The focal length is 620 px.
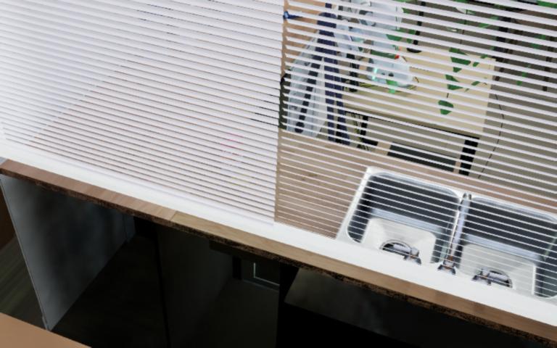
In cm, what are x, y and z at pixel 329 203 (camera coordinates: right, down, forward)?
(16.7, 9.6, 200.5)

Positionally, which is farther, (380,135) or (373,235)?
(380,135)

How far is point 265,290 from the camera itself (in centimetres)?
279.6

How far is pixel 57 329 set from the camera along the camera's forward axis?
8.791 feet

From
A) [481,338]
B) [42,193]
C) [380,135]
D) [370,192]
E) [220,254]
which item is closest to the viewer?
[481,338]

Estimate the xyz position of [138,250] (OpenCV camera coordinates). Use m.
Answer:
(-0.694, 0.380, 3.056)

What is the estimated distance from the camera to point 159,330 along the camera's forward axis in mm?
2693

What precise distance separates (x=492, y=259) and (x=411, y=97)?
944 millimetres

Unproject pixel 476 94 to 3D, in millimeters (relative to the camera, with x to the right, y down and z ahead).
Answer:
(904, -362, 2804)

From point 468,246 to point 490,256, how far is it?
80 millimetres

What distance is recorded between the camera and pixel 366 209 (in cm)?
219.2

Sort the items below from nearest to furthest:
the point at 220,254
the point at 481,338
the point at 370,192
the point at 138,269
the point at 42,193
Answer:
the point at 481,338 → the point at 370,192 → the point at 42,193 → the point at 220,254 → the point at 138,269

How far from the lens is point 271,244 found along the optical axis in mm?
1851

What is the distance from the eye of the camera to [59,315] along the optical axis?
8.867 feet

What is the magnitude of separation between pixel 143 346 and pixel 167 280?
0.611 m

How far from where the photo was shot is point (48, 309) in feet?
8.585

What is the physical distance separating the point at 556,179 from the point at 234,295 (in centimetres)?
208.4

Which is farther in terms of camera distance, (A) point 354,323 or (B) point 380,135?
(B) point 380,135

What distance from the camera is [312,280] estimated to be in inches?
79.58

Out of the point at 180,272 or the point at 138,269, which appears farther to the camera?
the point at 138,269

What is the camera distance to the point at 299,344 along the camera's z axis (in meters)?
2.056

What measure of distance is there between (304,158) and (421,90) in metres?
0.905

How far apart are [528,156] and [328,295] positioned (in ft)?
7.603
